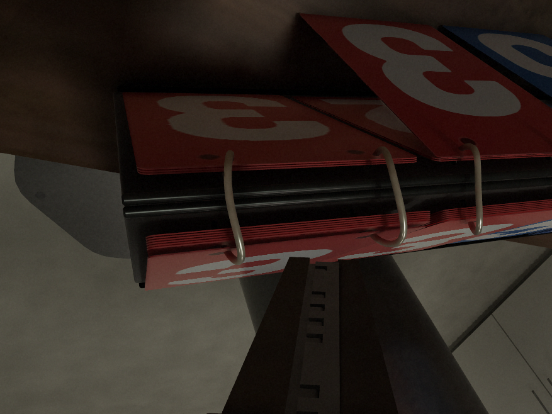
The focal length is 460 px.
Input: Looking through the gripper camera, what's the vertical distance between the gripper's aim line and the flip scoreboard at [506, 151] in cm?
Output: up: 1.3 centimeters
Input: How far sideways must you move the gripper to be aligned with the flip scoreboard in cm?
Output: right: 6.0 centimeters
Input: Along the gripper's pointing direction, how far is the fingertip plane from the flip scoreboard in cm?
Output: 8.5 centimeters
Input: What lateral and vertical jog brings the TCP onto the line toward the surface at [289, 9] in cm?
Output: left: 2.3 centimeters, up: 7.1 centimeters
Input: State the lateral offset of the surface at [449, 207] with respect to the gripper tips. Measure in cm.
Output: right: 4.5 centimeters
